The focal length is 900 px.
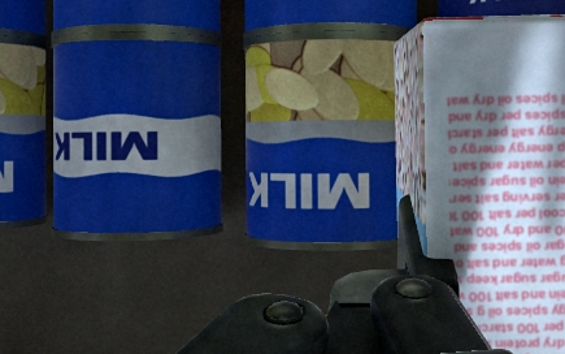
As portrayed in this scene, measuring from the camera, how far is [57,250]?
0.431 meters

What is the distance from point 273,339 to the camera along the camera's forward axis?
0.114 meters

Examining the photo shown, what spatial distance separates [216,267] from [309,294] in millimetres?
45

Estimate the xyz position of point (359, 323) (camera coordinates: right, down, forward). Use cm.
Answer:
(1.1, 2.0, 12.7)

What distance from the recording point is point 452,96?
0.447ft

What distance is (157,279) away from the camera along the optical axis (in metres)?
0.420

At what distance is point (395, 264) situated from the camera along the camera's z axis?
39.3 cm

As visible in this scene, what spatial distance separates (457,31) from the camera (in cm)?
13.5

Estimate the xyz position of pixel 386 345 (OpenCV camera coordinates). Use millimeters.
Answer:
(13, 21, 116)

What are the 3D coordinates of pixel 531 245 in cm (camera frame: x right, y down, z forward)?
(3.8, 1.0, 13.8)

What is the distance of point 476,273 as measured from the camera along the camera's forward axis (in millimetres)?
139

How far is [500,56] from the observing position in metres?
0.135

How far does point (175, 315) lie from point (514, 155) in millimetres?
301

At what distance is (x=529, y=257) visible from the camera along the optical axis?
0.138m
